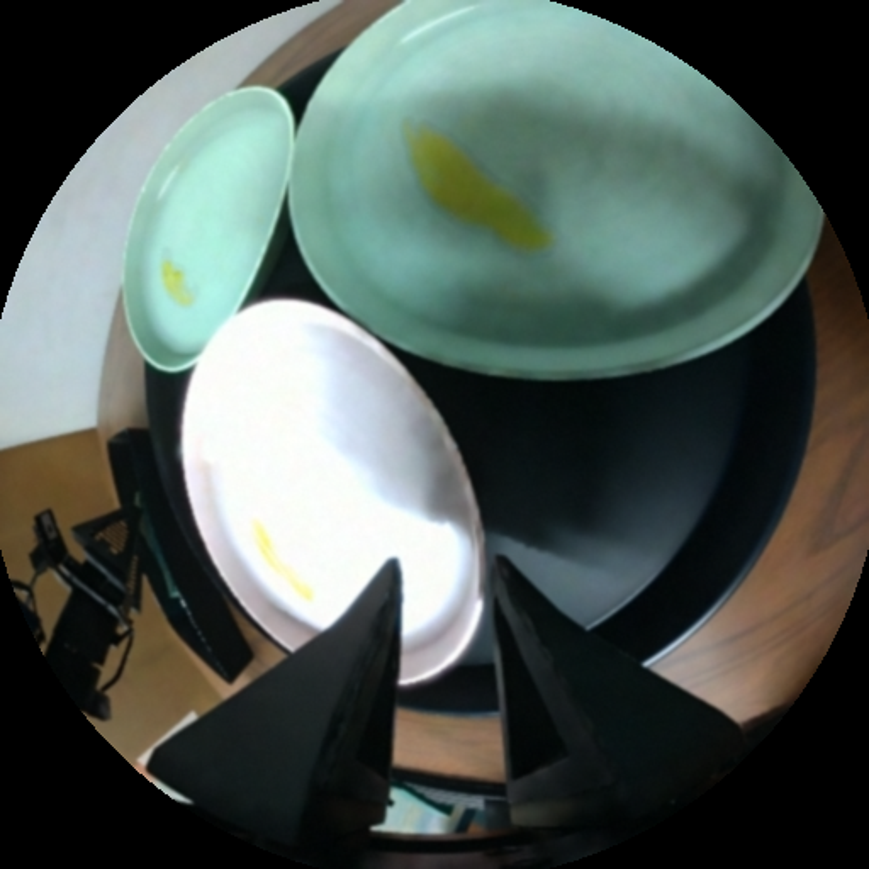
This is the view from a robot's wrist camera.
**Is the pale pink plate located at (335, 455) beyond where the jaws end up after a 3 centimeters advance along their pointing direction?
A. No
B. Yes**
B. Yes

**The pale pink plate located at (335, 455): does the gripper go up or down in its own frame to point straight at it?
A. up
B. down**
A. up

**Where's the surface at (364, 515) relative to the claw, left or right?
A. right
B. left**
B. left

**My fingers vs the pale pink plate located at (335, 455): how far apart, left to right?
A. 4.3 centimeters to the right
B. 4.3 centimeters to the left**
B. 4.3 centimeters to the left

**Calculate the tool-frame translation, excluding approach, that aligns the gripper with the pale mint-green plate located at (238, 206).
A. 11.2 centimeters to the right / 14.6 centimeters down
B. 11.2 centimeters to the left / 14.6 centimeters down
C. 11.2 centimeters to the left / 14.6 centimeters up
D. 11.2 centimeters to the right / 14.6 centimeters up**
C. 11.2 centimeters to the left / 14.6 centimeters up

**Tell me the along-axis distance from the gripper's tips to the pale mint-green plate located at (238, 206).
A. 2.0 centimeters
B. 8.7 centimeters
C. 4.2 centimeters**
B. 8.7 centimeters

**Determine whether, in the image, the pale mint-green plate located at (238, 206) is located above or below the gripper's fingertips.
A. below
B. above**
B. above

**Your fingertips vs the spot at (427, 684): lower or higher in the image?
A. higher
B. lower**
A. higher

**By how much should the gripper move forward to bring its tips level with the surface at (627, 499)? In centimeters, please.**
0.7 centimeters

